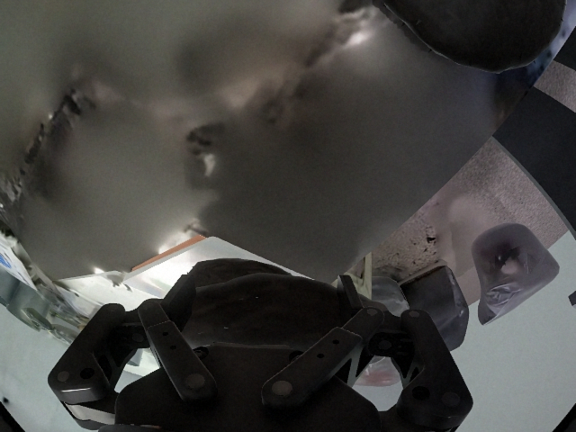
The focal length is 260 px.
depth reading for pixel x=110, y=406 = 0.05 metres
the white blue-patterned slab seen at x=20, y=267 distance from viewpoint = 0.45 metres
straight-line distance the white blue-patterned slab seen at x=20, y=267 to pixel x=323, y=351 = 0.88 metres
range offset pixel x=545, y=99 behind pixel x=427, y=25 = 0.11 metres
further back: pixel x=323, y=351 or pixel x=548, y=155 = pixel x=548, y=155
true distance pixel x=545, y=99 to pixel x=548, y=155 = 0.10 metres
